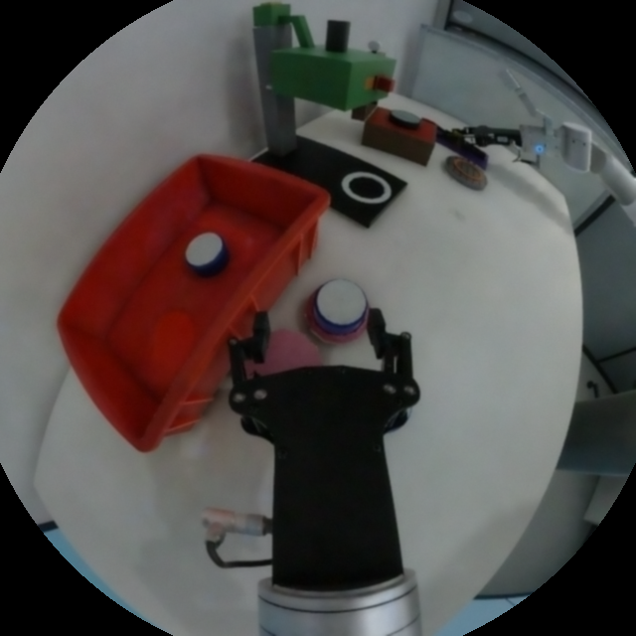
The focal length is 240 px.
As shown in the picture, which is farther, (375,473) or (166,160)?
(166,160)

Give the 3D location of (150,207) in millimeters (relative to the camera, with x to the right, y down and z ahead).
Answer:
(-174, -115, 189)

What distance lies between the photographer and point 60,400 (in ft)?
0.567

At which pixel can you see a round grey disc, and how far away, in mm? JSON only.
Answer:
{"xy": [462, 176], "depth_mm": 290}

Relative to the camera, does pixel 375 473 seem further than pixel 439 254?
No

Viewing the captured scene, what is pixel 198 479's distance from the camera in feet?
0.541

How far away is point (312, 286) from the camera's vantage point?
22.9 centimetres

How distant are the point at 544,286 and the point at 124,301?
558 mm

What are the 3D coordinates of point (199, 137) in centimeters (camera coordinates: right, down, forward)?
(-14.2, -21.6, 20.6)

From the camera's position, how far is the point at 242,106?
221 millimetres

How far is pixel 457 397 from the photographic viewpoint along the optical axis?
194 millimetres

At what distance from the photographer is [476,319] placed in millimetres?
221

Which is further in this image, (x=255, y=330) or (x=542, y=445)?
(x=542, y=445)

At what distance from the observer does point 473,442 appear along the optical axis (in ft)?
0.586

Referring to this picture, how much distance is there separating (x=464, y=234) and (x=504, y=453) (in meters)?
0.269

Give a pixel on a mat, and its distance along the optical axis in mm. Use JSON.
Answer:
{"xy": [447, 145], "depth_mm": 339}

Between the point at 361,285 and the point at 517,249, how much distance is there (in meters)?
0.263

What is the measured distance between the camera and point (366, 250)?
245 mm

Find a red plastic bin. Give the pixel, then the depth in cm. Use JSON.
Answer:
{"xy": [124, 321], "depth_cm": 20.8}

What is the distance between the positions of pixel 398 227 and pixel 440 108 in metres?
0.546
